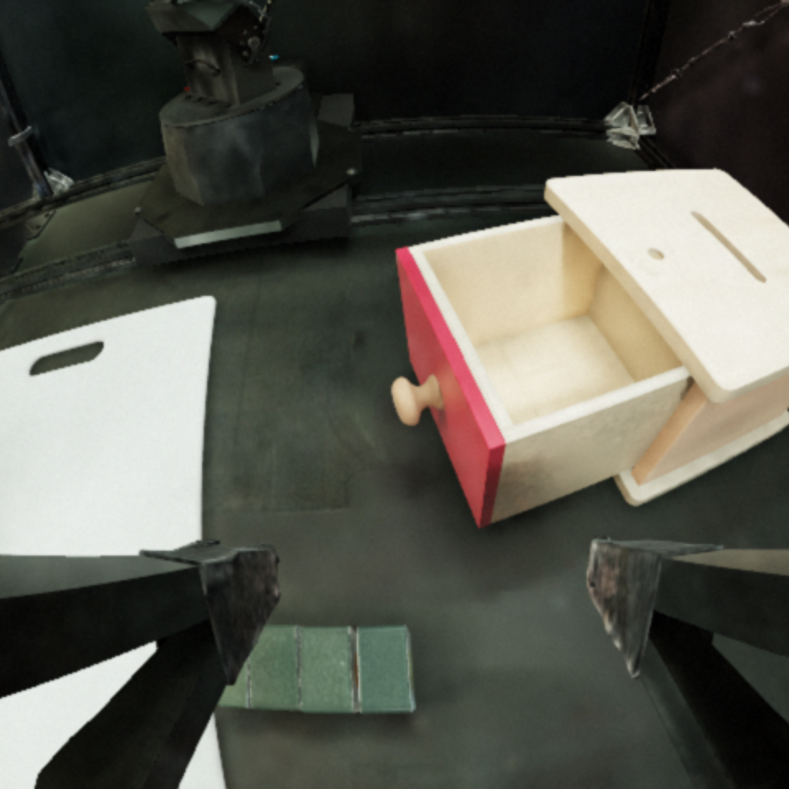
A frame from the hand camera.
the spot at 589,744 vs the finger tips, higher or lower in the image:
lower
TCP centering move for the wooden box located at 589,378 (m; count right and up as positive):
(0.094, 0.013)
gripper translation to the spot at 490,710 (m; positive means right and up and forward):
(0.027, -0.125, 0.073)
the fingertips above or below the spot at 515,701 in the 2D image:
above
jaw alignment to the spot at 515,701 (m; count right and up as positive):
(0.039, -0.122)
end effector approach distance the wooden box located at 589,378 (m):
0.187
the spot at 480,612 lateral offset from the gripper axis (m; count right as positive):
0.024
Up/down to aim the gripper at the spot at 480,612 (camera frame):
down
